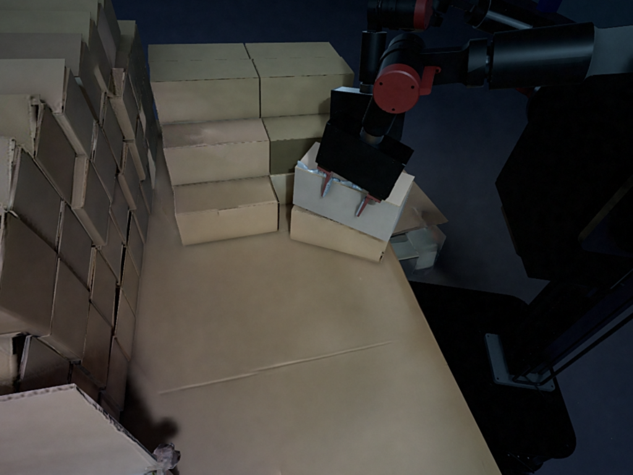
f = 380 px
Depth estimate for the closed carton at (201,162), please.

The camera is separated from the closed carton at (201,162) by 805 mm.

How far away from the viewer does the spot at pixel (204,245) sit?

The spot at pixel (204,245) has a depth from the camera of 845 mm.

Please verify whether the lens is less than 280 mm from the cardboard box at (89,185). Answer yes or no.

No.

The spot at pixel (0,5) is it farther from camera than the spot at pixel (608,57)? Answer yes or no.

Yes.

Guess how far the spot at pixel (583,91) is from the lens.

The distance from the camera to the spot at pixel (583,91) is 635 mm.

